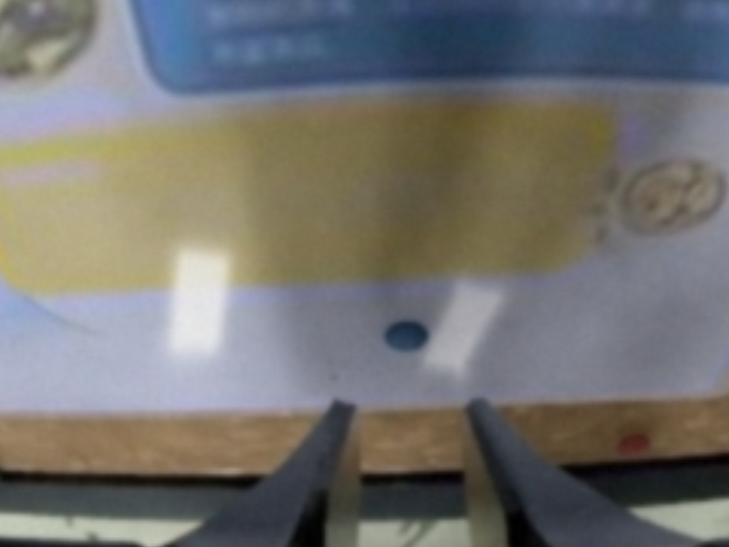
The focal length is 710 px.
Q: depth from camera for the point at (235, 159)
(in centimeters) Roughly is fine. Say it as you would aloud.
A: Twelve centimetres.
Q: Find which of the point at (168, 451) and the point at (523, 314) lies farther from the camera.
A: The point at (168, 451).
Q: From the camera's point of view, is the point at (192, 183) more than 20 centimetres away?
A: No.
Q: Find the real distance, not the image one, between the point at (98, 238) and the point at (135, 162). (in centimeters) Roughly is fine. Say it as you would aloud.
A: Two centimetres.
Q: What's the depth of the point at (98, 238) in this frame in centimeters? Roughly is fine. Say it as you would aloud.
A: Fourteen centimetres.
